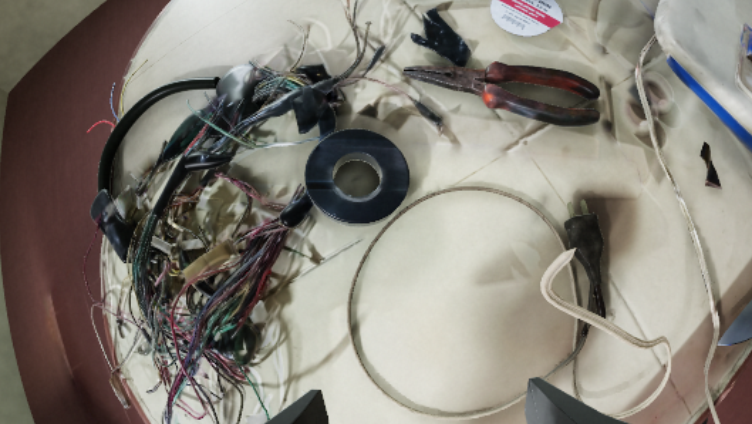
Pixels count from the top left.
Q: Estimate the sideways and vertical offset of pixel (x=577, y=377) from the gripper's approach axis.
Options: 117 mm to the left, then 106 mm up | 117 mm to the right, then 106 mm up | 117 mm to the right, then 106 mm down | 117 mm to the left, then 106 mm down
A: 117 mm to the right, then 106 mm down
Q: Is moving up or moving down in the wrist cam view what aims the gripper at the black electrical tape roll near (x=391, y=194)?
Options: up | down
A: up
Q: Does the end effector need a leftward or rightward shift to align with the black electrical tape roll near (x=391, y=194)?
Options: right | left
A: left
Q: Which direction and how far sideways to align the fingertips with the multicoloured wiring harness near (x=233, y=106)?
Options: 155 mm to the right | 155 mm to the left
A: 155 mm to the left
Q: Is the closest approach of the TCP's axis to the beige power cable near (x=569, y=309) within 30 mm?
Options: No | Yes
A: No
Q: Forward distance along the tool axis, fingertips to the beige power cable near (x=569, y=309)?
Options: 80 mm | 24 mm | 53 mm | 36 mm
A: 53 mm
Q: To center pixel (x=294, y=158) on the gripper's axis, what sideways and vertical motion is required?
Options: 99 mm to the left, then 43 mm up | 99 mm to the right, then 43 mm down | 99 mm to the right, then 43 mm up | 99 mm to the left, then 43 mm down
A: 99 mm to the left, then 43 mm up
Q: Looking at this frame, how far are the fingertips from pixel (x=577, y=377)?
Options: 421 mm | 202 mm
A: 202 mm
